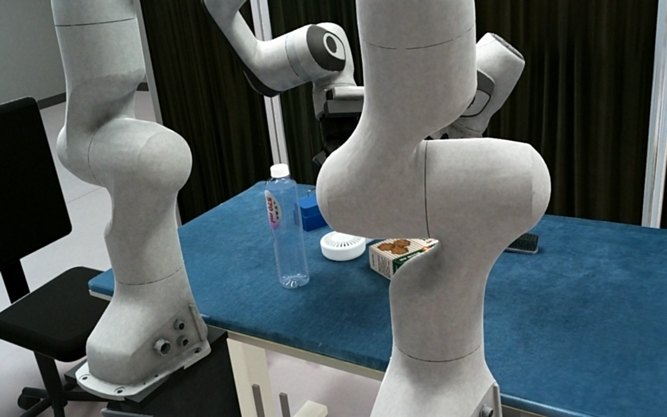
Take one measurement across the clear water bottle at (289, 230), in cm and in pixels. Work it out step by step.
Actual size ≈ 5.8 cm
Edges: (271, 233), (302, 229)
Size in pixels = sqrt((302 - 271)^2 + (233 - 229)^2) = 31 px
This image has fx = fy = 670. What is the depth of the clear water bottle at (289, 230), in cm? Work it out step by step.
Depth = focal length * actual size / size in pixels = 670 * 5.8 / 31 = 125.4 cm
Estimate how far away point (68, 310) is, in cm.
180.4
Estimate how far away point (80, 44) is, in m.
0.901
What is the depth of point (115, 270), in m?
1.044
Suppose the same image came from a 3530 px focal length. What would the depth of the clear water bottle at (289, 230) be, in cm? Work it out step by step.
Depth = focal length * actual size / size in pixels = 3530 * 5.8 / 31 = 660.5 cm
